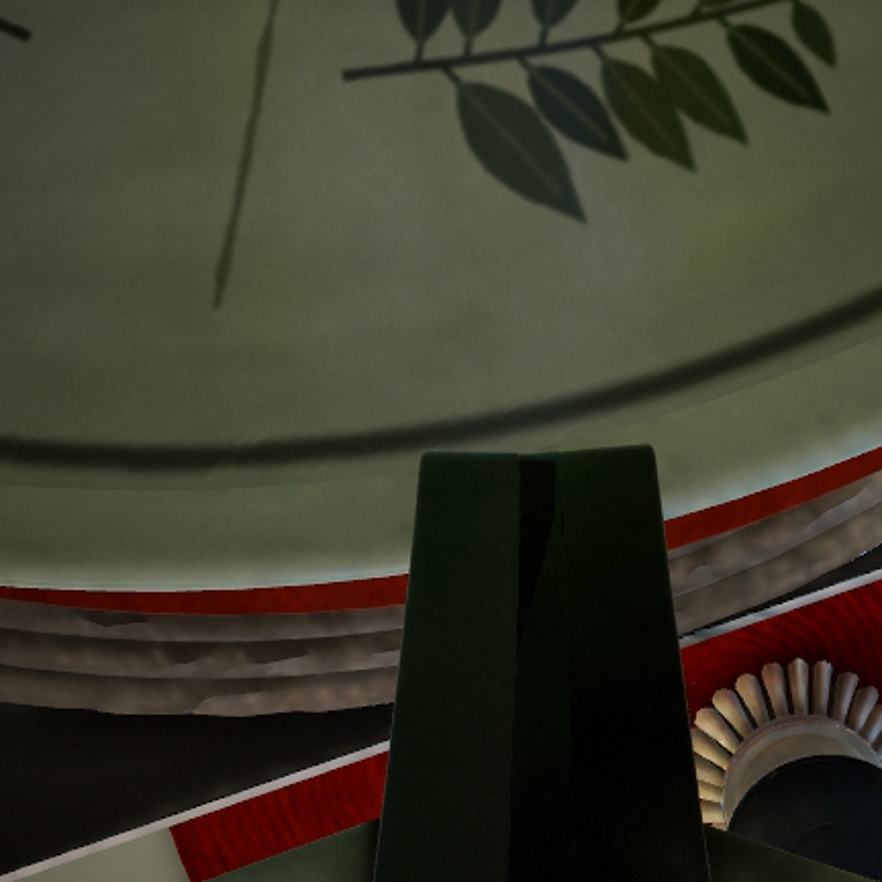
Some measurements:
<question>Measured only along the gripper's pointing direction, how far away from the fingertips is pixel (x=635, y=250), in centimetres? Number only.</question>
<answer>8.6</answer>
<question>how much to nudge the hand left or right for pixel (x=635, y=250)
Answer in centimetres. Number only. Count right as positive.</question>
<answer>1.0</answer>
